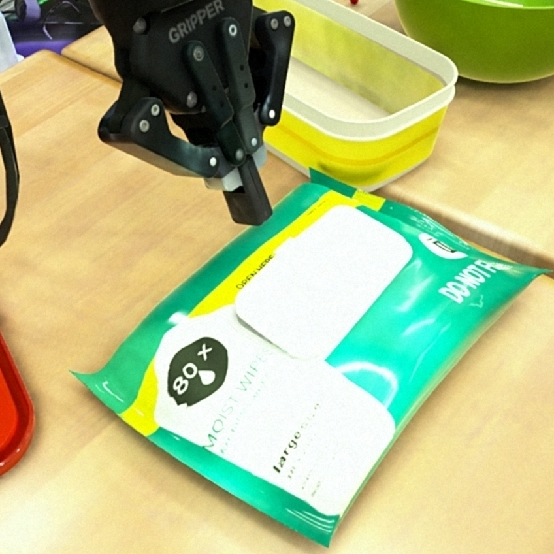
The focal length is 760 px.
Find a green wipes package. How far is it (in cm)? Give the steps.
Location: (212, 366)
Endpoints: (220, 249), (417, 409)
Size in pixels = √((417 − 220)² + (409 − 249)²) = 254 px
Real size ≈ 14.2 cm
Distance from the camera = focal length × real size ÷ size in pixels = 760 × 14.2 ÷ 254 = 42.5 cm
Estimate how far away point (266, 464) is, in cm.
36.3
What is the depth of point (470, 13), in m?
0.55
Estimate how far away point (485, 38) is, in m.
0.55
